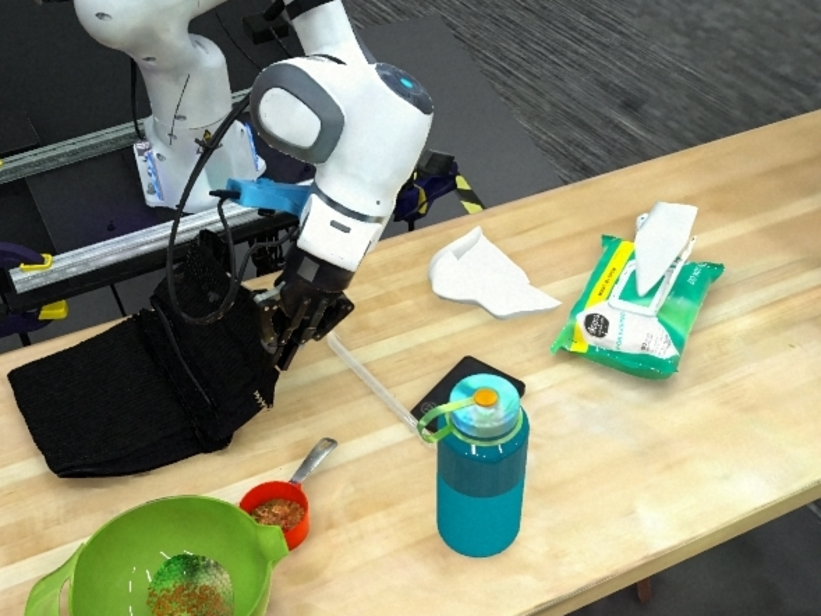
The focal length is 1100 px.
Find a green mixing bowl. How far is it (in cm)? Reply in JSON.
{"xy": [126, 577], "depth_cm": 111.1}
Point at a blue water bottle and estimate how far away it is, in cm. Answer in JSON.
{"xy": [469, 519], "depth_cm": 112.1}
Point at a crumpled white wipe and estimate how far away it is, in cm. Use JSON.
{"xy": [470, 283], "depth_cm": 142.7}
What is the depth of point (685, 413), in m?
1.332
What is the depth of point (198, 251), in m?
1.288
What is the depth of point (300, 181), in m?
1.686
